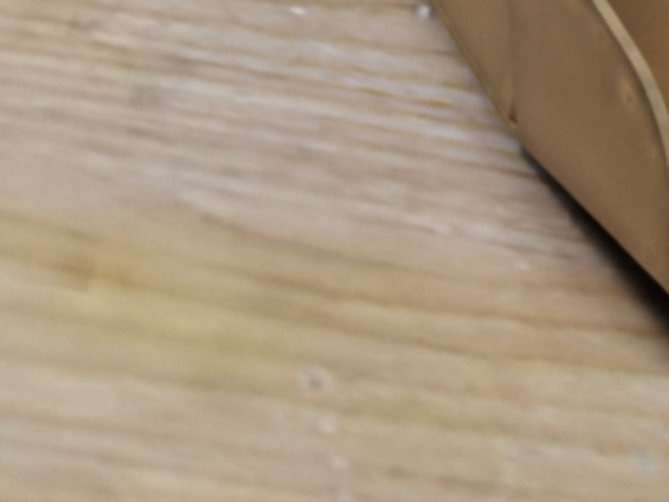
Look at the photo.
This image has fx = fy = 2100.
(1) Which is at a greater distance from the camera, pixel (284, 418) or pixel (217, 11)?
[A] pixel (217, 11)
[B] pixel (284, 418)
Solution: A
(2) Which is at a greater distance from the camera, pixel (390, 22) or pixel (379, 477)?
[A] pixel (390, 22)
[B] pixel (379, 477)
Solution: A
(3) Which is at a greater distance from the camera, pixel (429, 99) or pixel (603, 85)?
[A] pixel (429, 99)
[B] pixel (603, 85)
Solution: A
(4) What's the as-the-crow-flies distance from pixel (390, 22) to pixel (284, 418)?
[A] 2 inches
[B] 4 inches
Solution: B
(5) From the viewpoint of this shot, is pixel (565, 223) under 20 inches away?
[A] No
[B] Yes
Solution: B
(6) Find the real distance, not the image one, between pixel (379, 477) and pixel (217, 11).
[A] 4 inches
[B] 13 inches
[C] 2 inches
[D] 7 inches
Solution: A
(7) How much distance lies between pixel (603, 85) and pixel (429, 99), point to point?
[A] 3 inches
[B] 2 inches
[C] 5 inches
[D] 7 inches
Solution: B
